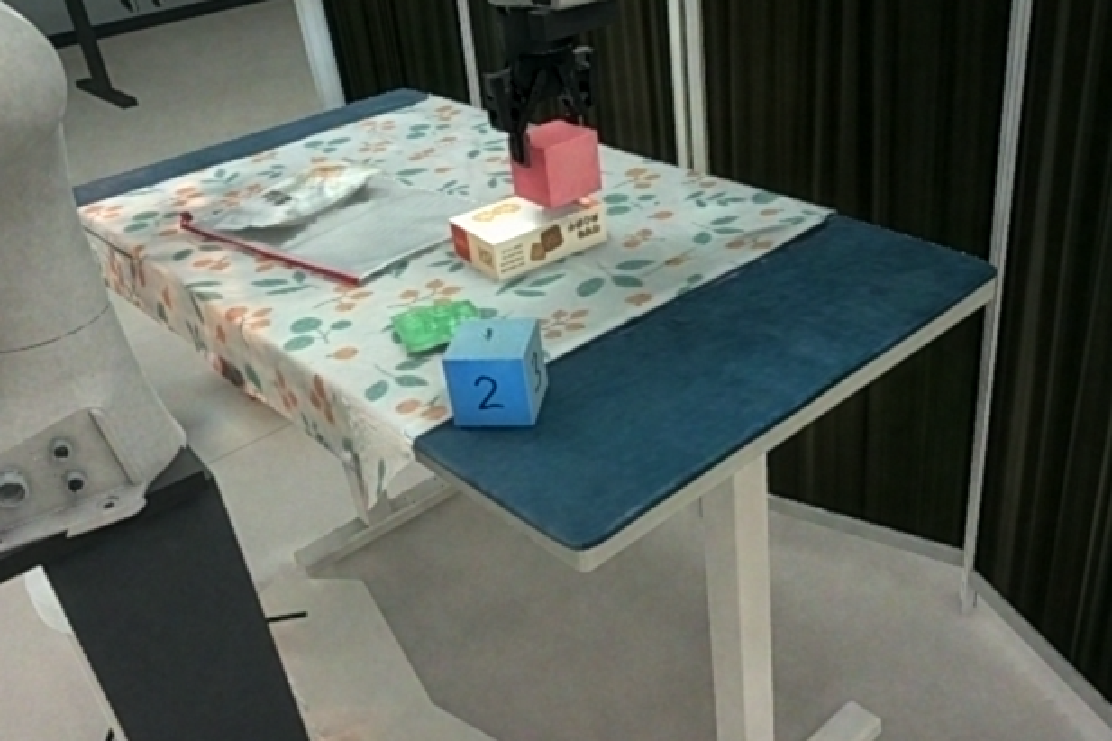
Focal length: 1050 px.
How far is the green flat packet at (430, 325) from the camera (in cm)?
107.5
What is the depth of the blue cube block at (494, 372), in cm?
92.1
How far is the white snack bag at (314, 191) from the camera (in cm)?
137.3
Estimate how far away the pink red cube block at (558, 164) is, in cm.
114.4
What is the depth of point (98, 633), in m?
0.860
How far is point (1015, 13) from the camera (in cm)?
121.7
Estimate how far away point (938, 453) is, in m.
1.593
